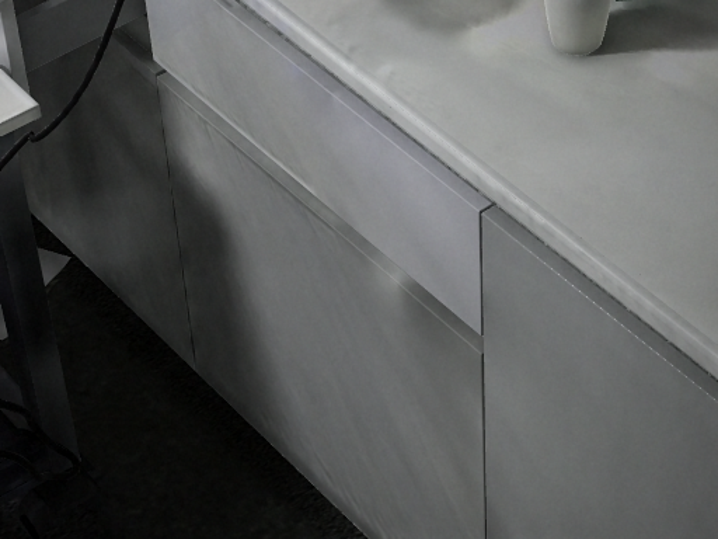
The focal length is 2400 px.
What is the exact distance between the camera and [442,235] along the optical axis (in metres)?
2.430

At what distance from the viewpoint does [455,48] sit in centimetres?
242.4

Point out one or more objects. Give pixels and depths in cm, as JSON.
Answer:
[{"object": "drawer", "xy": [300, 115], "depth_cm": 256.6}]

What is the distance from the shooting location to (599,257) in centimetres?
219.8

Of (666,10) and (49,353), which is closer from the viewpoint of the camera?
(666,10)

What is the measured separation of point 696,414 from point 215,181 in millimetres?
839

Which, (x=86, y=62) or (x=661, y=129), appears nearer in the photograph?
(x=661, y=129)

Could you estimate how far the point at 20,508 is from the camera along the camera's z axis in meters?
3.143

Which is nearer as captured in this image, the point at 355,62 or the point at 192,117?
the point at 355,62

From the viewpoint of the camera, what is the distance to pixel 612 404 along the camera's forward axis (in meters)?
2.311

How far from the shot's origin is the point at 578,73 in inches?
93.94

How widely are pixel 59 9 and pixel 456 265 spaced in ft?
1.973

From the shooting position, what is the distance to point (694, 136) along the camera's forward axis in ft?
7.580

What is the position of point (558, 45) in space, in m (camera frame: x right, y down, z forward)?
(0.200, -0.224, 2.403)

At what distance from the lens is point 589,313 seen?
2263mm

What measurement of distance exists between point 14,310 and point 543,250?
83.2 cm

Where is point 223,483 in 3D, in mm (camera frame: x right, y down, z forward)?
(-181, 285, 3205)

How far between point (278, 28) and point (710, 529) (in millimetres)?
686
